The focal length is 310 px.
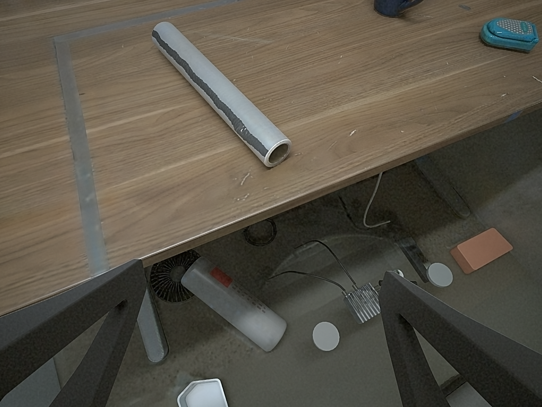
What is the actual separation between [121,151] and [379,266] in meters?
1.108

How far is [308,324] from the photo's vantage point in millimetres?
1135

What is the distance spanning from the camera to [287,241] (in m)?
1.297

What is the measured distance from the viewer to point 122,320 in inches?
3.94

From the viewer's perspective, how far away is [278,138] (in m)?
0.381

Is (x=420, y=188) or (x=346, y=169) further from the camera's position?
(x=420, y=188)

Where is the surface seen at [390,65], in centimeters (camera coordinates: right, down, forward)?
(20.7, -23.9, 53.1)

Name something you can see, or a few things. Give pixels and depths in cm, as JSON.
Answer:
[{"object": "long white roll", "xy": [256, 133], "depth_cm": 38.9}, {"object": "flat orange slab", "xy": [464, 255], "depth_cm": 122.6}, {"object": "turquoise case", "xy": [501, 27], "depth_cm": 54.3}]

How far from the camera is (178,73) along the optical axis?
1.654ft

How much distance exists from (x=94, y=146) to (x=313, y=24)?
449 mm

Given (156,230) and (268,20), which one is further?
(268,20)

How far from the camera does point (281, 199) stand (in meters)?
0.390

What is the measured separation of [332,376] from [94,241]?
983 mm

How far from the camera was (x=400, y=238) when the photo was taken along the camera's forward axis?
1.287 m

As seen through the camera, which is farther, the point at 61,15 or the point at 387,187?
the point at 387,187

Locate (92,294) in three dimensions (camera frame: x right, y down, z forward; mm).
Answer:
(-48, 24, 82)

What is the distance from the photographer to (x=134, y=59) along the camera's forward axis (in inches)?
20.42

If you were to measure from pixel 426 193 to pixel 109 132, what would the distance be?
138.9 centimetres
